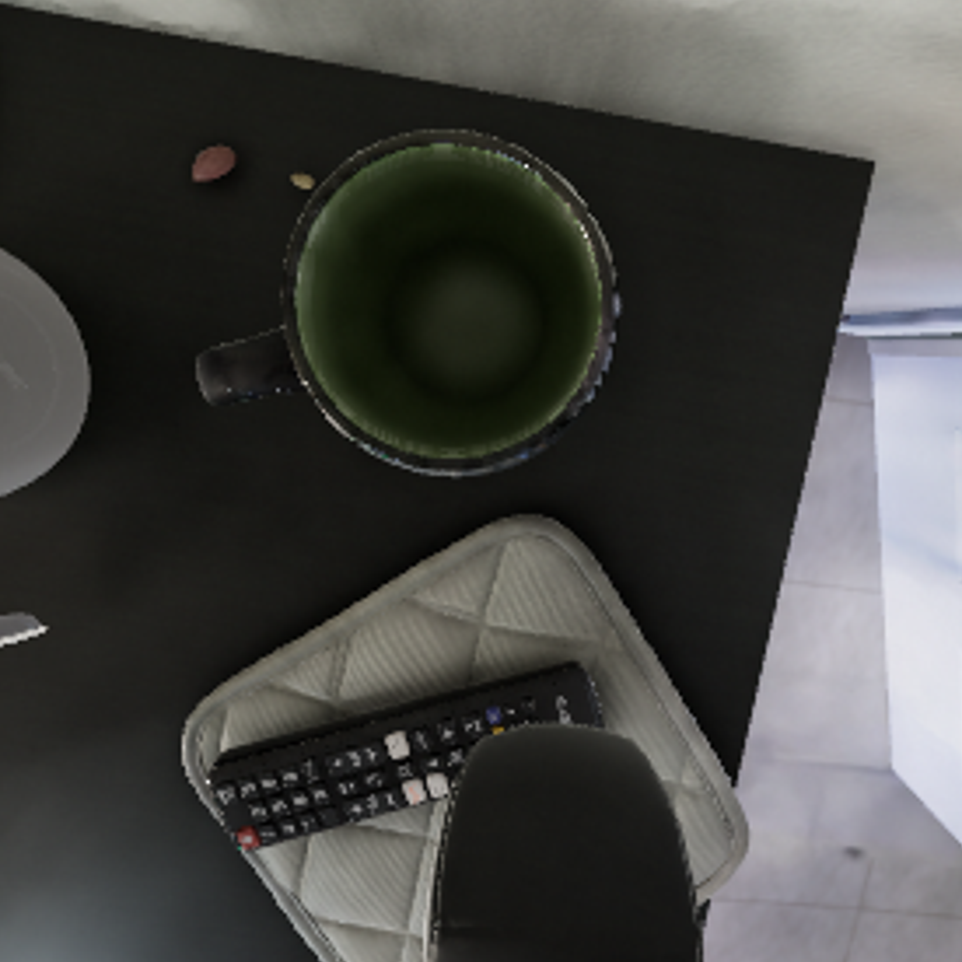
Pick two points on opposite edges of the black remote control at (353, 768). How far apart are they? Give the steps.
Actual size ≈ 16.3 cm
Opposite edges: (214, 807), (598, 702)
Size in pixels = √((598 - 214)² + (807 - 702)²) = 398 px
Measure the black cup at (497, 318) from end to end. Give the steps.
Actual size ≈ 8.9 cm
Opposite edges: (286, 248), (612, 356)
Size in pixels = √((612 - 286)² + (356 - 248)²) = 343 px
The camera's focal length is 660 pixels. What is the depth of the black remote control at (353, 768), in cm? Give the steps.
Distance from the camera = focal length · actual size / size in pixels = 660 · 16.3 / 398 = 27.0 cm
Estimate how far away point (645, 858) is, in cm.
9.3
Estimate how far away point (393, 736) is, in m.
0.27
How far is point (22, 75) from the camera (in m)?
0.26
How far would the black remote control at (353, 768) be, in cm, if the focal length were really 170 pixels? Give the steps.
Distance from the camera = focal length · actual size / size in pixels = 170 · 16.3 / 398 = 7.0 cm
